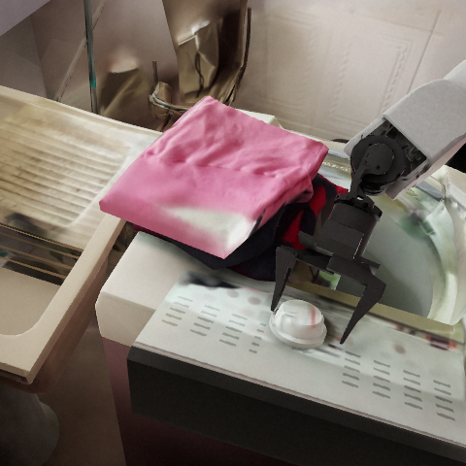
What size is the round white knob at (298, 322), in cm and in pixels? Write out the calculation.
Actual size ≈ 6.9 cm
Opposite edges: (272, 314), (326, 332)
Apparent size = √((326 − 272)² + (332 − 314)²) = 57 px
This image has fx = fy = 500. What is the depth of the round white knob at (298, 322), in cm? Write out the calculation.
Distance = focal length × actual size / apparent size = 500 × 6.9 / 57 = 60.5 cm
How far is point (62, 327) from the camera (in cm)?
76.7
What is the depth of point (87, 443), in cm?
140.2
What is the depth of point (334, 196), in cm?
80.7
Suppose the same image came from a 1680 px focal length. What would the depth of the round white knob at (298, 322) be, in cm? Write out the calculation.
Distance = focal length × actual size / apparent size = 1680 × 6.9 / 57 = 203.4 cm
